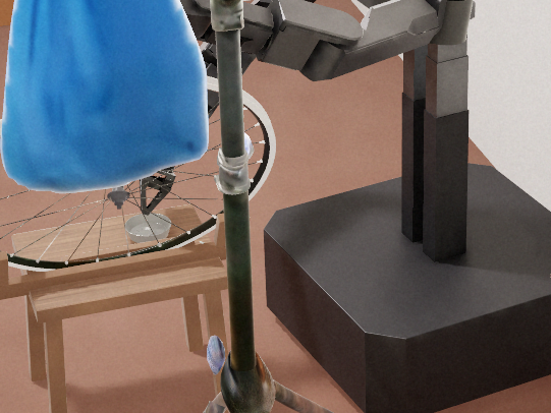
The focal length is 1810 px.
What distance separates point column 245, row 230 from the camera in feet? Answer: about 10 ft
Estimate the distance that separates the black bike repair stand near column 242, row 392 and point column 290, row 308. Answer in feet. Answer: about 2 ft
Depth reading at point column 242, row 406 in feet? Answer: about 11 ft
